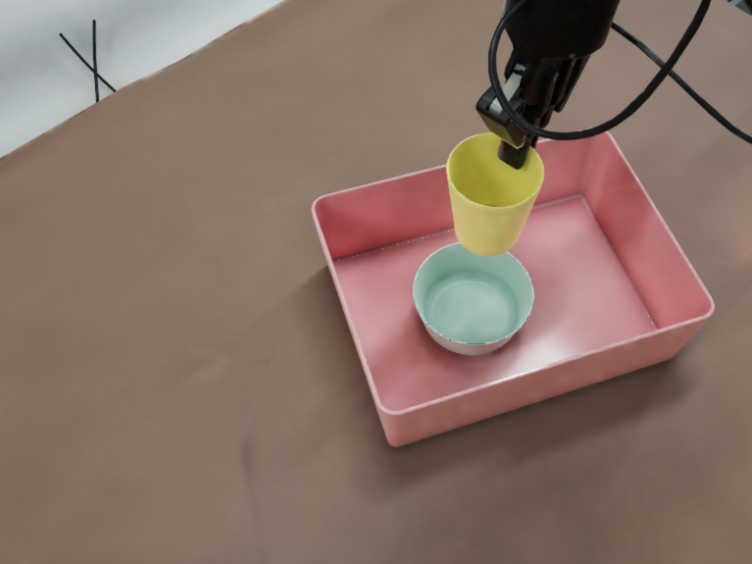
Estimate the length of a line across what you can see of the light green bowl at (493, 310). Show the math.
True size ≈ 11.8 cm
Edge pixels: (412, 288), (530, 312)
Size in the image = √((530 - 412)² + (312 - 288)²) = 120 px
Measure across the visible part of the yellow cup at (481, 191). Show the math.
True size ≈ 7.1 cm
Edge pixels: (447, 177), (530, 211)
Size in the image = √((530 - 447)² + (211 - 177)²) = 90 px
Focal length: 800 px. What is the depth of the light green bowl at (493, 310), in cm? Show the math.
Distance = focal length × true size / size in the image = 800 × 11.8 / 120 = 78.7 cm
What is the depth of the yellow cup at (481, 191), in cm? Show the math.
Distance = focal length × true size / size in the image = 800 × 7.1 / 90 = 63.1 cm
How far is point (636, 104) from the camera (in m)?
0.428
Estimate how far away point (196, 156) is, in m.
0.937
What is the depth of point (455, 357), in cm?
80.5
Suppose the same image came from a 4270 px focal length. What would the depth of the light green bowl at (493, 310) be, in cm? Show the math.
Distance = focal length × true size / size in the image = 4270 × 11.8 / 120 = 419.9 cm
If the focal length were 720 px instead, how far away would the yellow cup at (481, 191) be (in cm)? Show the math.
Distance = focal length × true size / size in the image = 720 × 7.1 / 90 = 56.8 cm
